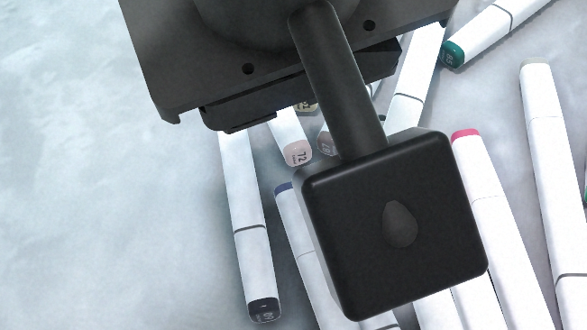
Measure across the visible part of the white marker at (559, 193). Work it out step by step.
Real span ~ 1.6 cm
Edges: (538, 197), (578, 190)
Apparent span = sqrt((578 - 538)**2 + (197 - 190)**2) = 41 px
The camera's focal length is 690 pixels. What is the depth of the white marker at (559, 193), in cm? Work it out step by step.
Distance = focal length * real span / apparent span = 690 * 1.6 / 41 = 26.9 cm
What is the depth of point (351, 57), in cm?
18.9
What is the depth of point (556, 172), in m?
0.288
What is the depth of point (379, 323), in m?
0.262
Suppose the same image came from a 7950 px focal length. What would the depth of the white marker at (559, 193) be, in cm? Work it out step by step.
Distance = focal length * real span / apparent span = 7950 * 1.6 / 41 = 310.2 cm
